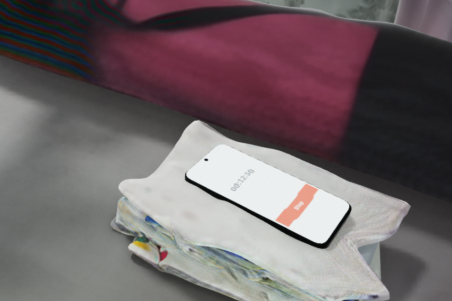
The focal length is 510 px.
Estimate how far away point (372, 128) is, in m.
0.563
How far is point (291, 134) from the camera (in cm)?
60.2
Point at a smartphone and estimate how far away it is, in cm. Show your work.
Location: (274, 199)
Opposite edges: (197, 161), (340, 229)
Apparent size = sqrt((340 - 197)^2 + (229 - 161)^2) = 158 px
Real size: about 15.9 cm
Distance = focal length * real size / apparent size = 510 * 15.9 / 158 = 51.3 cm
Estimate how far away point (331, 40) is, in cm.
57.0
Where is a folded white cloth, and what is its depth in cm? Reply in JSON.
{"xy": [165, 197], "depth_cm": 49.0}
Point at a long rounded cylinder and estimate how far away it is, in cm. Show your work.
Location: (277, 58)
Opposite edges: (254, 138), (294, 7)
Apparent size = sqrt((294 - 254)^2 + (138 - 7)^2) = 137 px
Real size: about 16.6 cm
Distance = focal length * real size / apparent size = 510 * 16.6 / 137 = 61.8 cm
